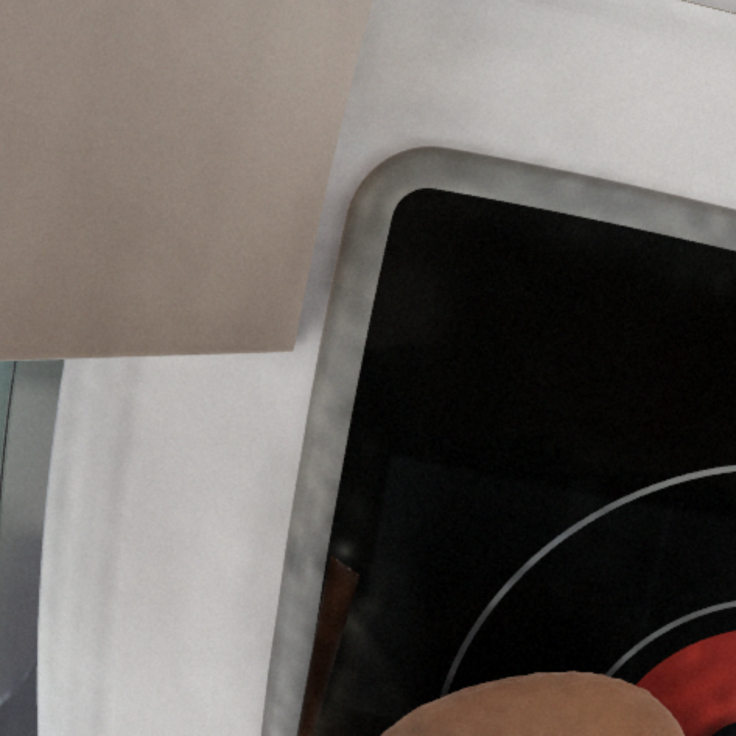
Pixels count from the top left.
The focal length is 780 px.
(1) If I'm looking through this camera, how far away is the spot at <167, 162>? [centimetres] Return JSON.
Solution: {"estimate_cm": 7.3}
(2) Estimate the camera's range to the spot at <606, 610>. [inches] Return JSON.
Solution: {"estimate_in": 4.7}
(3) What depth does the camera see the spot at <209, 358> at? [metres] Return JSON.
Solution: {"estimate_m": 0.133}
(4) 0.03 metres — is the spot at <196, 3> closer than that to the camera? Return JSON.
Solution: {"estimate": false}
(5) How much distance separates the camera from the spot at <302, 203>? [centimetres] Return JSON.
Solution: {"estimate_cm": 11.8}
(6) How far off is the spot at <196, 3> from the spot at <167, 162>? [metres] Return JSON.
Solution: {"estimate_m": 0.016}
